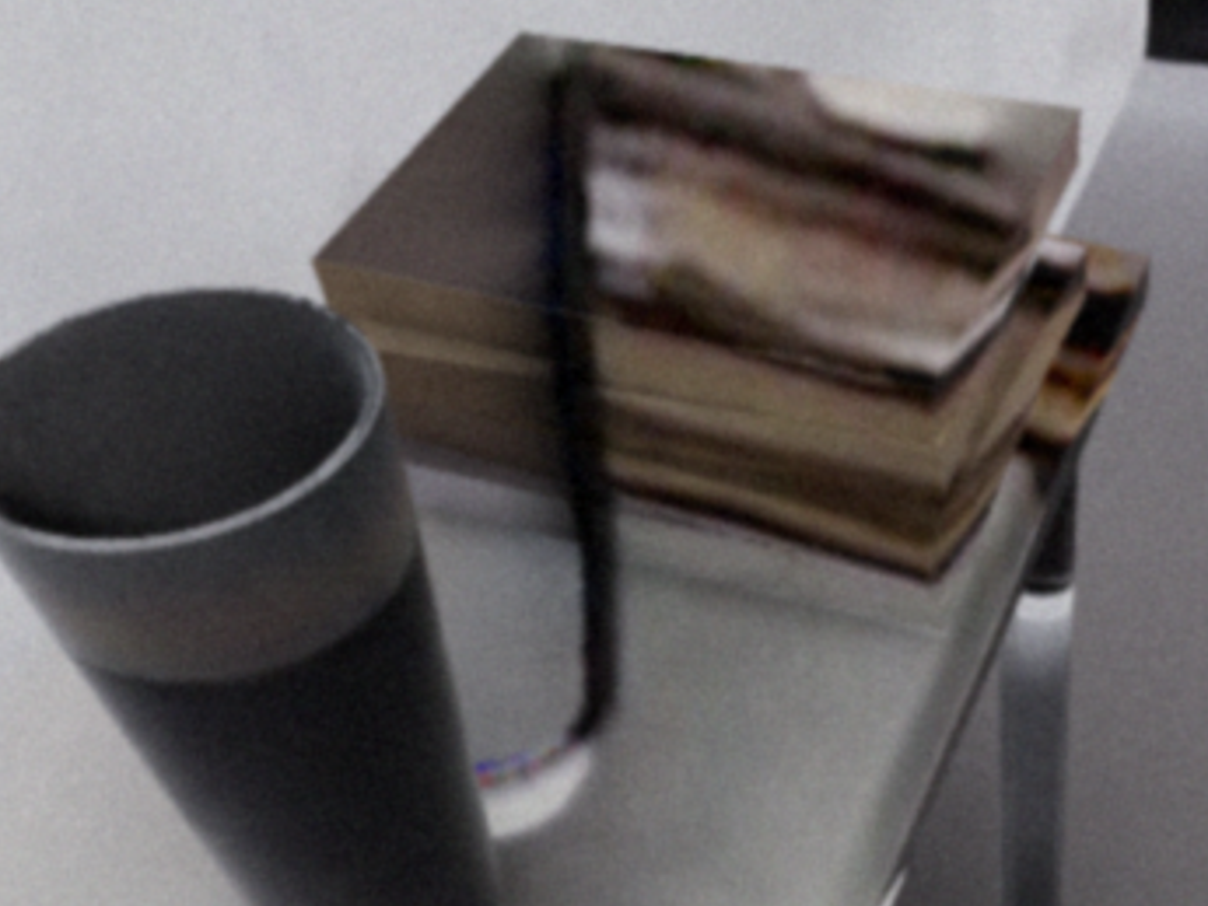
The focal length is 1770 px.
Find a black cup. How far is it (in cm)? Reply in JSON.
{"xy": [155, 568], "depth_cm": 29.2}
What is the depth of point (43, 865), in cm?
44.4
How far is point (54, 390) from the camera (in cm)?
34.3
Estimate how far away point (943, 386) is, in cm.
41.9
